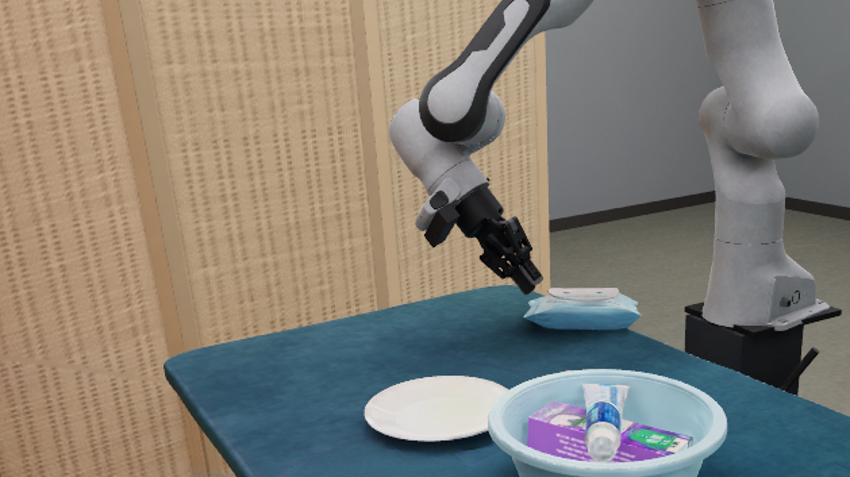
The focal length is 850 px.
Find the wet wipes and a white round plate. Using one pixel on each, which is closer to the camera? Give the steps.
Wet wipes: at (553, 312), depth ≈ 144.7 cm
White round plate: at (404, 412), depth ≈ 116.5 cm
Comparison: 116.5 < 144.7
Closer to the camera: white round plate
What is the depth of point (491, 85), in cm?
122.2
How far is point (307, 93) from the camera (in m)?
1.832
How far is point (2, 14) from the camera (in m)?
1.464
